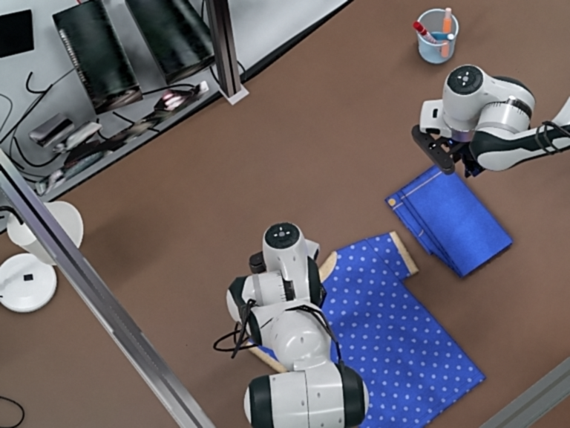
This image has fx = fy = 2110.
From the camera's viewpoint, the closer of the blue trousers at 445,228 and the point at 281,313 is the point at 281,313.
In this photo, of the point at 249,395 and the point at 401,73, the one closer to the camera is the point at 249,395.
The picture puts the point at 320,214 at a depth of 15 ft.
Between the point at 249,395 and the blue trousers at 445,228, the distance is 3 ft.
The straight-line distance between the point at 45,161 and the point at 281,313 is 3 ft.
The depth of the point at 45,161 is 15 ft.
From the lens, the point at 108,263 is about 15 ft away.
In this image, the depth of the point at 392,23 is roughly 16 ft.
